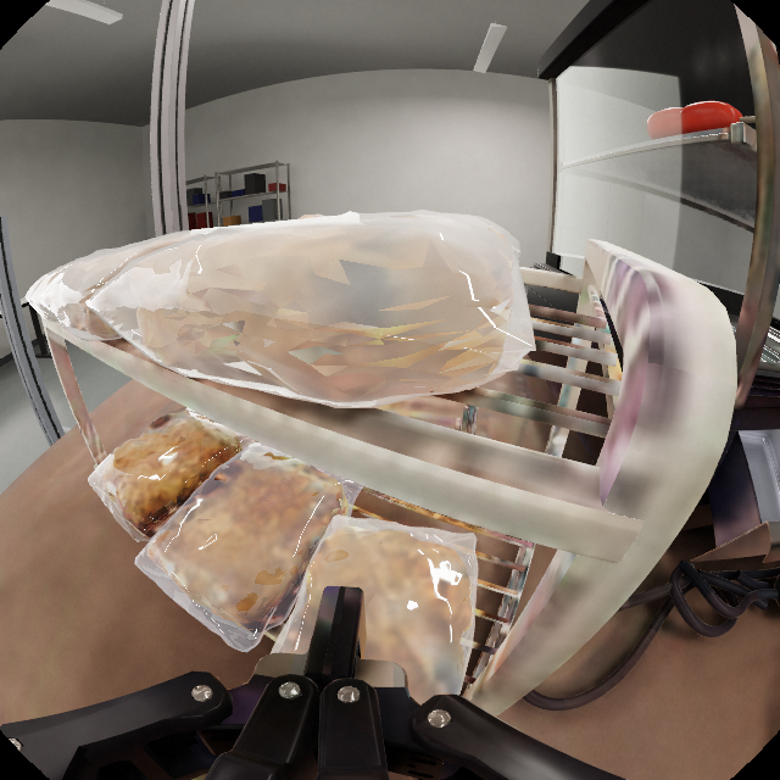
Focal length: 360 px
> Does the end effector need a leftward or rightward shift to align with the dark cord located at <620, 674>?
right
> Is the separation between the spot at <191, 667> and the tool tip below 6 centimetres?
No
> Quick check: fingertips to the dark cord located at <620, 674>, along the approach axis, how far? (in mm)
5
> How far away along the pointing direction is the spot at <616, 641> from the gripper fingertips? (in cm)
2.8
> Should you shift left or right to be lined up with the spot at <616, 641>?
right
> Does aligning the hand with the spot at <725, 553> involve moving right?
Yes
